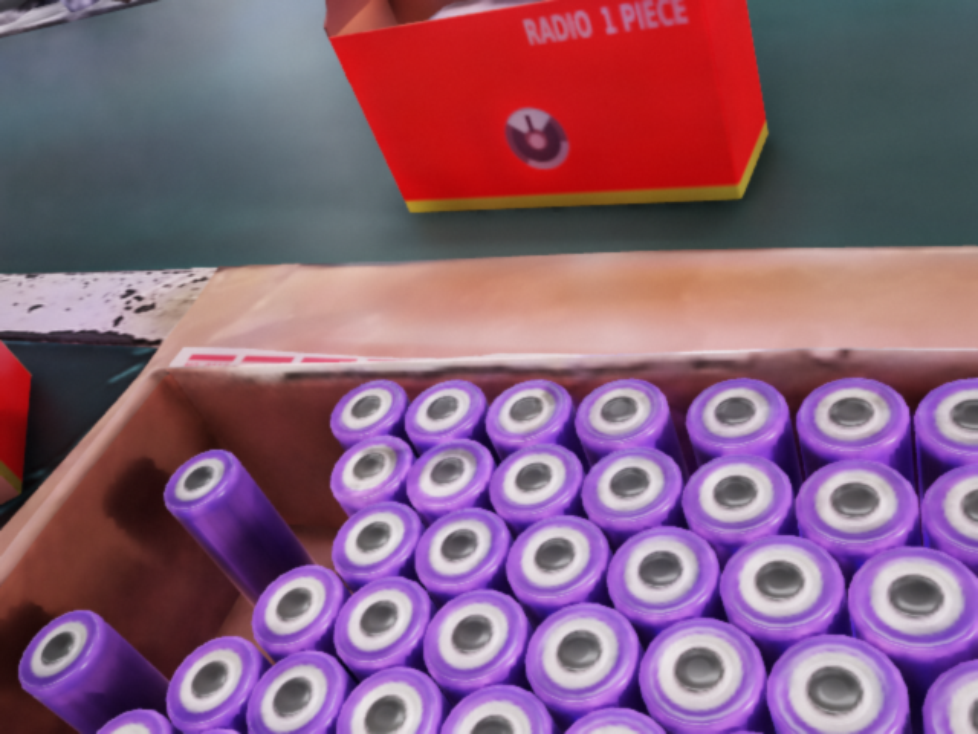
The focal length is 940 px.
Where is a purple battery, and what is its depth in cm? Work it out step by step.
Position in the image: (229, 540)
Edges: (203, 550), (268, 500)
Size in the image = sqrt((268 - 203)**2 + (550 - 500)**2) = 82 px
True size ~ 1.8 cm
Distance = focal length * true size / size in the image = 940 * 1.8 / 82 = 20.6 cm
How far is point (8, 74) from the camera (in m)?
0.863
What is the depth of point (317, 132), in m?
0.515
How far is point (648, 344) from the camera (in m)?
0.287
